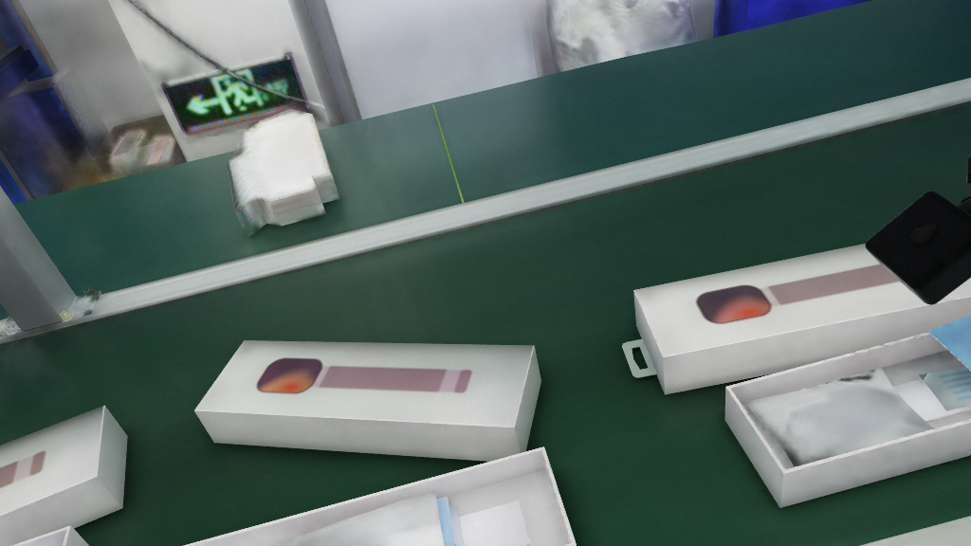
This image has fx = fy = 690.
longest extent of the watch box near (x=468, y=404): 24.3 centimetres
width of the watch box near (x=468, y=404) in scene: 8.3 centimetres
closest between the white notched block near (x=284, y=151) and the watch box near (x=468, y=404): the watch box
